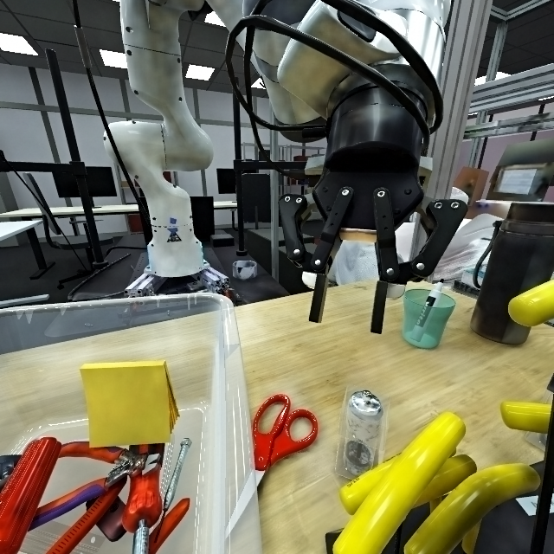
**Question:** Are the camera and the yellow hex key near (363, 539) separated by more than 0.04 m?
**Answer:** Yes

**Question:** How far do you reckon the red screwdriver near (41, 464) is from the yellow hex key near (363, 539), in m? No need to be exact. Leave out the unit.
**Answer:** 0.27

**Question:** Could you estimate how far the spot at pixel (352, 335) is from the camera, in m? No need to be exact. Leave out the unit.
**Answer:** 0.48

